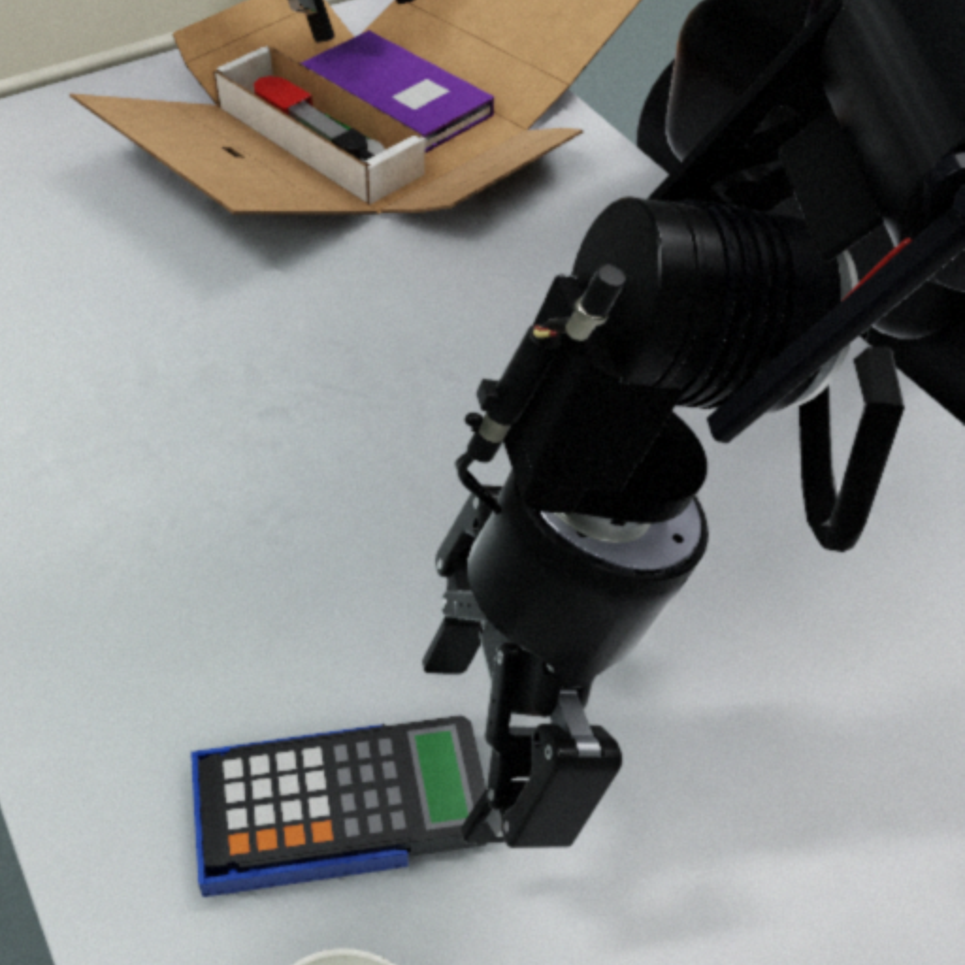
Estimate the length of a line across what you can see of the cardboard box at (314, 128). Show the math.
Real span ≈ 6.7 cm
Endpoints: (295, 157), (341, 88)
Apparent span = √((341 − 295)² + (157 − 88)²) = 83 px
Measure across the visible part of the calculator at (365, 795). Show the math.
Real span ≈ 13.6 cm
Endpoints: (202, 819), (484, 778)
Apparent span = √((484 − 202)² + (819 − 778)²) = 285 px
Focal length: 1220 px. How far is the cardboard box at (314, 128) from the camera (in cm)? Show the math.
Distance from the camera = focal length × real span / apparent span = 1220 × 6.7 / 83 = 98.5 cm
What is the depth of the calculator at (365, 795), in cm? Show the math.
Distance from the camera = focal length × real span / apparent span = 1220 × 13.6 / 285 = 58.2 cm
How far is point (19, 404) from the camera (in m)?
0.791
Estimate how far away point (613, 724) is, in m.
0.622
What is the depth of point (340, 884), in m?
0.573
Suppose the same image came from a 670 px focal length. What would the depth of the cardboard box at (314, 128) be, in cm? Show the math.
Distance from the camera = focal length × real span / apparent span = 670 × 6.7 / 83 = 54.1 cm
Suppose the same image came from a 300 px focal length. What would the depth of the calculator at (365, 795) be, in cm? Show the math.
Distance from the camera = focal length × real span / apparent span = 300 × 13.6 / 285 = 14.3 cm
